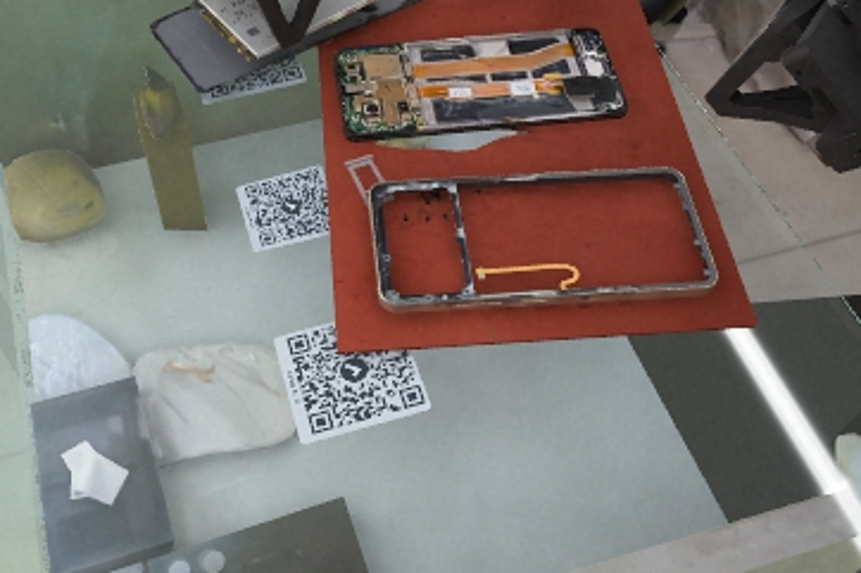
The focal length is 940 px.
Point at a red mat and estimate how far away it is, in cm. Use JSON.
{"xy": [510, 10], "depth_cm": 58.9}
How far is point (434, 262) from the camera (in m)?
0.479
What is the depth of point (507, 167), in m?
0.515
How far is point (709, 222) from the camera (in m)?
0.492
